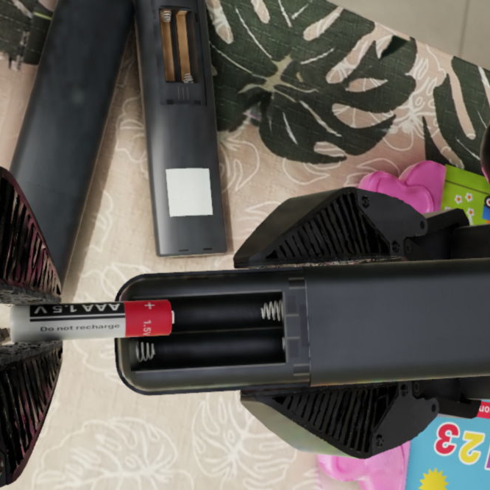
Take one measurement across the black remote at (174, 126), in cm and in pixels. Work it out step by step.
Real size ≈ 4.7 cm
Edges: (144, 129), (216, 123)
Size in pixels = √((216 − 144)² + (129 − 123)²) = 72 px
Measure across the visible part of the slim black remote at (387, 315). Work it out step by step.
Real size ≈ 3.7 cm
Edges: (385, 262), (391, 381)
Size in pixels = √((391 − 385)² + (381 − 262)²) = 119 px
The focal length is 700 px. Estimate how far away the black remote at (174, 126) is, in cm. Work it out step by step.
Distance = focal length × real size ÷ size in pixels = 700 × 4.7 ÷ 72 = 45.7 cm
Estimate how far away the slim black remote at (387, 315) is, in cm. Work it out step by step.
Distance = focal length × real size ÷ size in pixels = 700 × 3.7 ÷ 119 = 21.8 cm
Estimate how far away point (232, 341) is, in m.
0.23
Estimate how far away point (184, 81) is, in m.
0.45
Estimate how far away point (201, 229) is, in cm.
45.2
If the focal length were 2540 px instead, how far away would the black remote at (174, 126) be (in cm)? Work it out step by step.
Distance = focal length × real size ÷ size in pixels = 2540 × 4.7 ÷ 72 = 165.8 cm
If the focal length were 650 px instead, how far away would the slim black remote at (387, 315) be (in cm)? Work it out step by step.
Distance = focal length × real size ÷ size in pixels = 650 × 3.7 ÷ 119 = 20.2 cm
